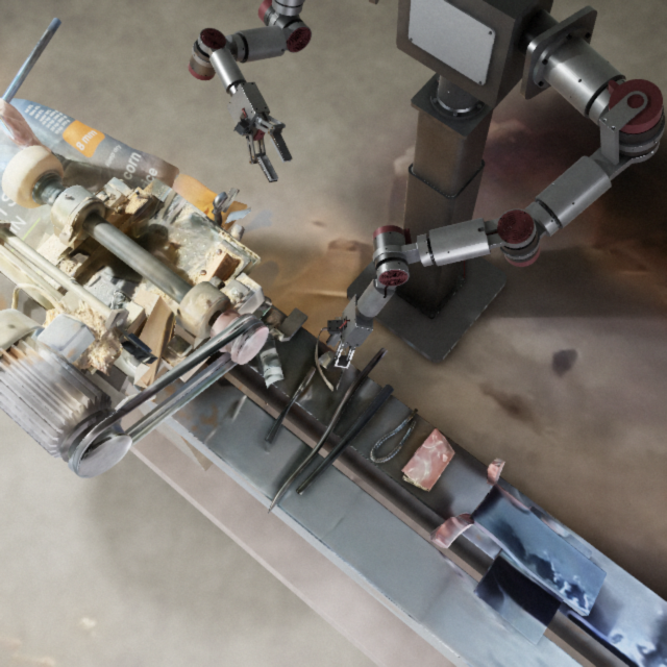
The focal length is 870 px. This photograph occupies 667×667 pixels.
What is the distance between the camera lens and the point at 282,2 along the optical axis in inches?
80.94

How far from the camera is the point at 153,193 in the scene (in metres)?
1.91

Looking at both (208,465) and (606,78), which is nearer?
(606,78)

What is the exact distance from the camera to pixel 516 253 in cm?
170.4

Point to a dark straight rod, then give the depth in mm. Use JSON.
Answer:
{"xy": [314, 476], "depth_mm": 1920}

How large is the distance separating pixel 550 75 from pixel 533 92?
7.7cm

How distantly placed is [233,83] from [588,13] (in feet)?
2.48

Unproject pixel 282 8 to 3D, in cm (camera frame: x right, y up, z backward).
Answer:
(-12.0, 77.3, -207.3)

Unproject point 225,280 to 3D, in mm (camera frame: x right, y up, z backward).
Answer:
(-224, 109, -1806)

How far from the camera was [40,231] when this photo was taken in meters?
2.13

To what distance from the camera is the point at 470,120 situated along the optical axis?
2.07 m

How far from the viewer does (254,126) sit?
6.193ft

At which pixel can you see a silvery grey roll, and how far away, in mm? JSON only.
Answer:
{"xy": [266, 357], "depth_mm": 2011}

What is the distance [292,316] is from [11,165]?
27.61 inches

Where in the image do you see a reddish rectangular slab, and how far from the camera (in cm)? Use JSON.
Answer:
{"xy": [424, 476], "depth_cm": 191.8}

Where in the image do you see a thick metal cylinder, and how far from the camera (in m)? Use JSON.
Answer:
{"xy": [156, 268], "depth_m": 1.737}

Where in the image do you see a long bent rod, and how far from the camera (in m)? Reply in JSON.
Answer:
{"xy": [292, 476], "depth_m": 1.928}

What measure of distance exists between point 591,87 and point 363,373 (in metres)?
0.79

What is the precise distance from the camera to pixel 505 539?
1826 millimetres

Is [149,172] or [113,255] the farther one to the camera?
[149,172]

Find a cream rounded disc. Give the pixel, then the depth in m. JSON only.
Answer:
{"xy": [33, 168], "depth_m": 1.786}

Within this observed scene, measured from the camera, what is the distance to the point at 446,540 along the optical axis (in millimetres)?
1757
